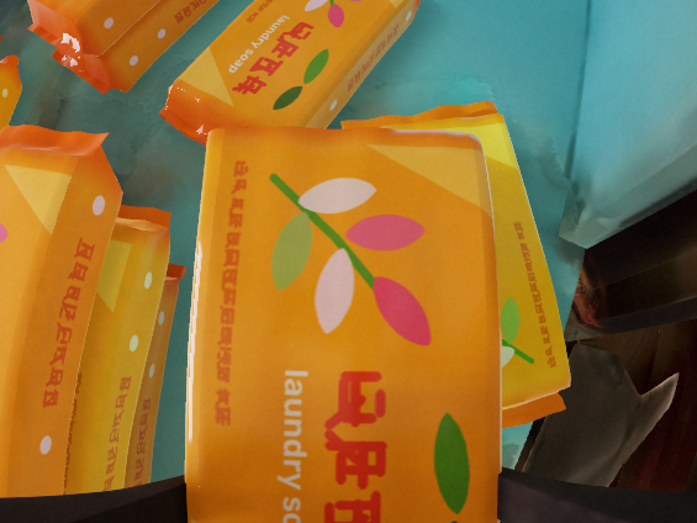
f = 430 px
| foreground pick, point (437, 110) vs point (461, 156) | point (461, 156) |
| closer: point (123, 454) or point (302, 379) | point (302, 379) |
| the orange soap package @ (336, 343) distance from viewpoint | 79 mm |
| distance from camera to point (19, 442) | 77 mm |
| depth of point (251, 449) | 74 mm |
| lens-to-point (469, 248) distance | 83 mm |
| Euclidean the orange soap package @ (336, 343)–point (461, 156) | 47 mm |
